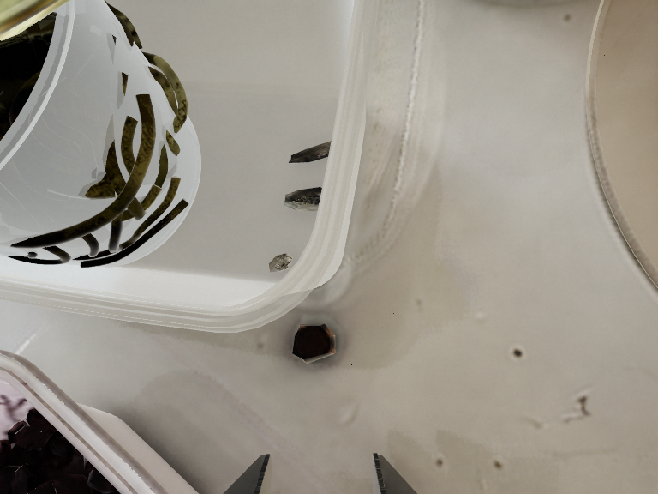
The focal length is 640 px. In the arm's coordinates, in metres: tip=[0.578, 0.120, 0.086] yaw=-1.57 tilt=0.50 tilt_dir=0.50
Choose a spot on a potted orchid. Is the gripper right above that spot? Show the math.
Potted orchid: pixel (147, 147)
Spot straight below the gripper: (382, 443)
Error right in the image ≈ -0.060 m
Error up in the image ≈ 0.092 m
Image right, in the arm's axes = (cos(yaw), sin(yaw)) = (cos(-1.57), sin(-1.57)) = (0.001, -1.000)
Image up, in the arm's axes = (-sin(yaw), cos(yaw)) = (1.000, 0.001)
Move = error right × image right + error up × image up = -0.060 × (0.001, -1.000) + 0.092 × (1.000, 0.001) = (0.092, 0.060) m
Target = tip + move = (0.578, 0.120) + (0.092, 0.060) = (0.670, 0.180) m
Length of the move = √(0.092² + 0.060²) = 0.110 m
Lined up (within 0.02 m)? 0.110 ≥ 0.02, so no
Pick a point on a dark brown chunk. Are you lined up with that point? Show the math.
Dark brown chunk: pixel (312, 337)
Spot straight below the gripper: (382, 443)
Error right in the image ≈ -0.024 m
Error up in the image ≈ 0.038 m
Image right, in the arm's axes = (cos(yaw), sin(yaw)) = (cos(-1.57), sin(-1.57)) = (0.001, -1.000)
Image up, in the arm's axes = (-sin(yaw), cos(yaw)) = (1.000, 0.001)
Move = error right × image right + error up × image up = -0.024 × (0.001, -1.000) + 0.038 × (1.000, 0.001) = (0.038, 0.024) m
Target = tip + move = (0.578, 0.120) + (0.038, 0.024) = (0.616, 0.144) m
Length of the move = √(0.038² + 0.024²) = 0.045 m
Lined up (within 0.02 m)? 0.045 ≥ 0.02, so no
